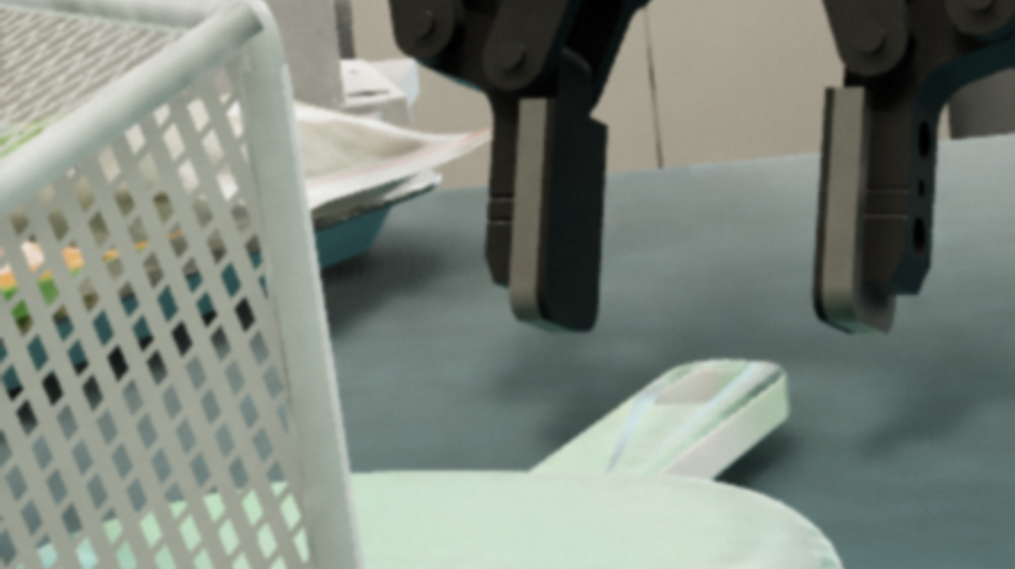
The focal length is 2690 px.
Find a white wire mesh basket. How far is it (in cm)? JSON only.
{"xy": [227, 37], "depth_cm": 25.1}
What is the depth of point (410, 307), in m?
0.60
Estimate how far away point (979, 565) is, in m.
0.38
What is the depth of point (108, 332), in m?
0.57
